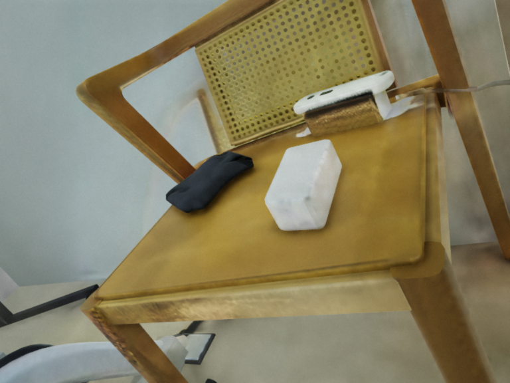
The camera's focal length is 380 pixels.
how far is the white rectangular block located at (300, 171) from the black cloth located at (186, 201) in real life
about 23.6 centimeters
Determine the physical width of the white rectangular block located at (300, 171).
about 7.2 centimeters
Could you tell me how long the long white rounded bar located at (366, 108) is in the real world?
about 13.0 centimeters
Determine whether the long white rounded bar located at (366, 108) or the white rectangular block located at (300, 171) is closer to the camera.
the white rectangular block
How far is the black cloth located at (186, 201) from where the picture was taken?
about 60.2 centimeters
